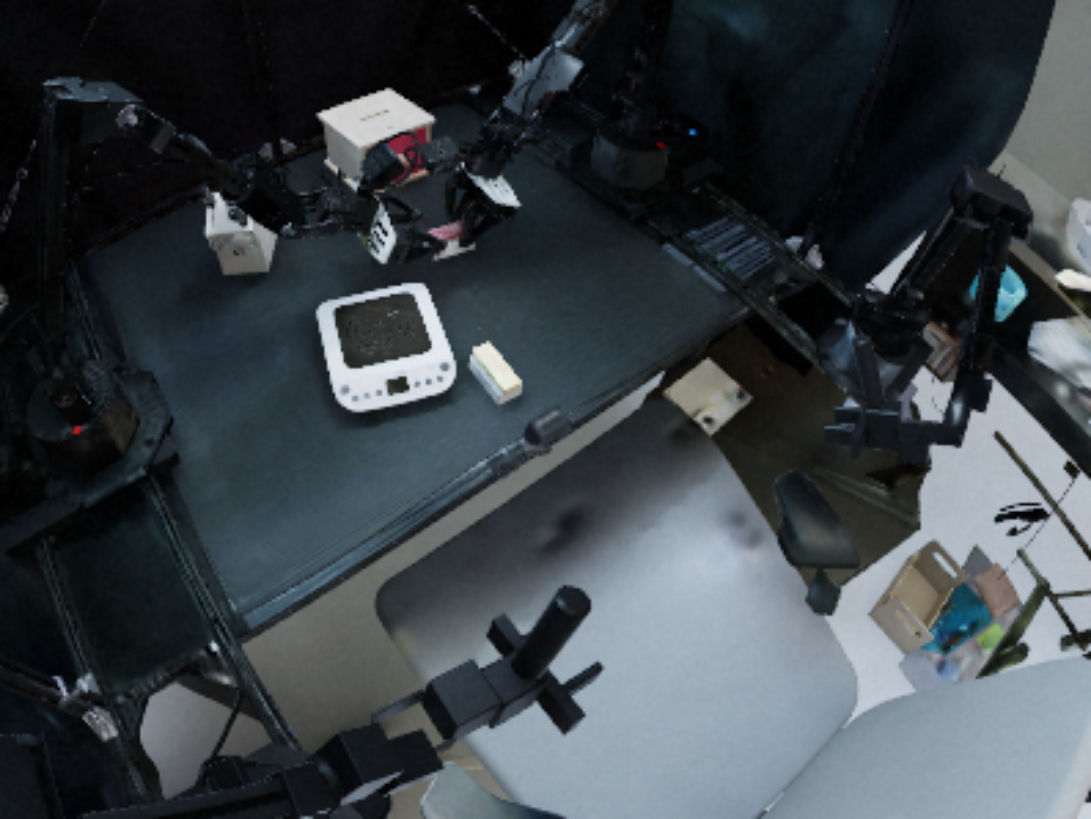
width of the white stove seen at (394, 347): 0.154 m
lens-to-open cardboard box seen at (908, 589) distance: 1.354 m
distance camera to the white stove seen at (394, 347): 0.795 m
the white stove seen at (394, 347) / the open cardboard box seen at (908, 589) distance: 1.536 m
